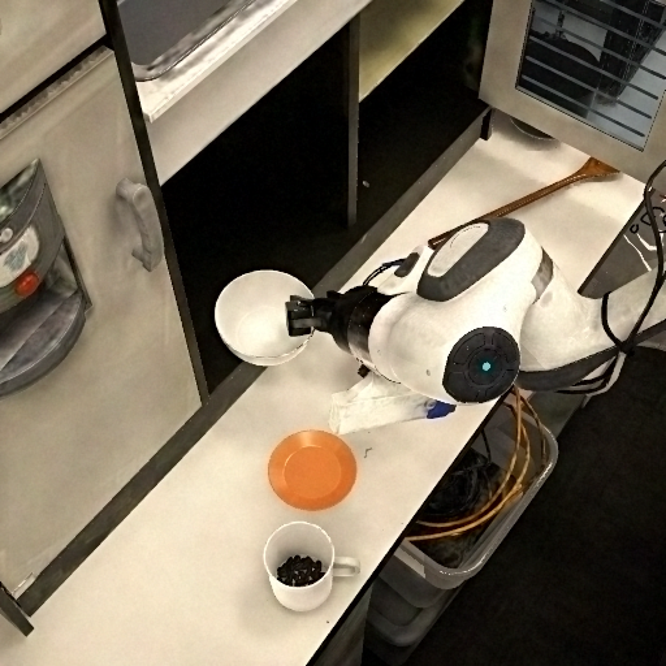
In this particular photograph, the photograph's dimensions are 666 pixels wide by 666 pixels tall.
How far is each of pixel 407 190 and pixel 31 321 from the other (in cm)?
61.1

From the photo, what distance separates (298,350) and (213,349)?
0.111 meters

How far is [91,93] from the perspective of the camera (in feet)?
2.301

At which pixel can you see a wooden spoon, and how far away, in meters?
(596, 169), 1.399 meters

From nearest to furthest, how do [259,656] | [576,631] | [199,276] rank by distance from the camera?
[259,656] → [199,276] → [576,631]

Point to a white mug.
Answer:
(303, 532)

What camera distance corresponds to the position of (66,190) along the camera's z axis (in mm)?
735

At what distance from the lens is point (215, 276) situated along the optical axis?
1222mm

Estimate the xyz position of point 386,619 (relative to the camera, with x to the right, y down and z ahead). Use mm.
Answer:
(90, 477, 1677)

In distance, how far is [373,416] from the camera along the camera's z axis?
1014 mm

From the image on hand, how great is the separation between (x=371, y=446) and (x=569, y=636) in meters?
0.962

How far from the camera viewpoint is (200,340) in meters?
1.172

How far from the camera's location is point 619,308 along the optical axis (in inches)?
35.54

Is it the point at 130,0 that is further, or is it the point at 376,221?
the point at 376,221

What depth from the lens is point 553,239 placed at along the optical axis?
1347mm

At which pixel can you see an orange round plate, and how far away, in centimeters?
[312, 485], 115.3 centimeters

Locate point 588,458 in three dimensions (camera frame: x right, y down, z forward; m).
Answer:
(0.541, 0.266, 2.136)

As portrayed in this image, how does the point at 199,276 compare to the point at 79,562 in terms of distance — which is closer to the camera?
the point at 79,562

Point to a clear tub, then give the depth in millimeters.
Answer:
(441, 576), 1345 millimeters

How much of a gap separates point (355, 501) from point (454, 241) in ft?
1.208

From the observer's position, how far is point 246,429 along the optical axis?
1197 mm
